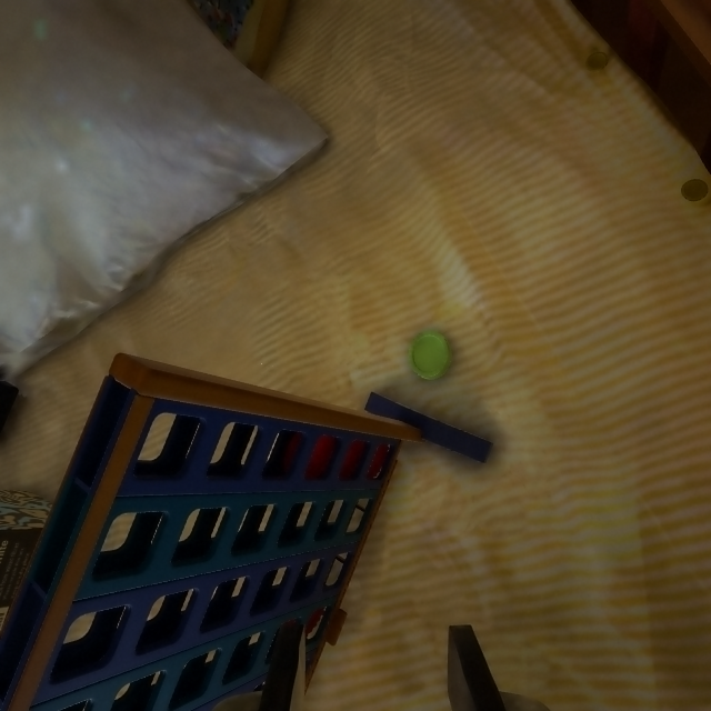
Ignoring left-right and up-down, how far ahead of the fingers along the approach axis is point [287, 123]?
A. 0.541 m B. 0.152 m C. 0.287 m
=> C
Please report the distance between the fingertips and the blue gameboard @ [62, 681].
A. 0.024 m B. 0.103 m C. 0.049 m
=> B
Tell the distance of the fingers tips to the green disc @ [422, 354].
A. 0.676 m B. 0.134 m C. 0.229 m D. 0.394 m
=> C
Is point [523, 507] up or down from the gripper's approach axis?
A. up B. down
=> B
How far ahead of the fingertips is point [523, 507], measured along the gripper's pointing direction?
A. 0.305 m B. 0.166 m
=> B
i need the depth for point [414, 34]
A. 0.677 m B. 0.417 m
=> B
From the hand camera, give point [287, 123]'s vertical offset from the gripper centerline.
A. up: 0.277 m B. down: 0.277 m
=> A
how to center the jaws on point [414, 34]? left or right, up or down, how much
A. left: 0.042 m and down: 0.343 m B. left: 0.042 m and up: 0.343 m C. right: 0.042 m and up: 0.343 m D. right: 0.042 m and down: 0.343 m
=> C
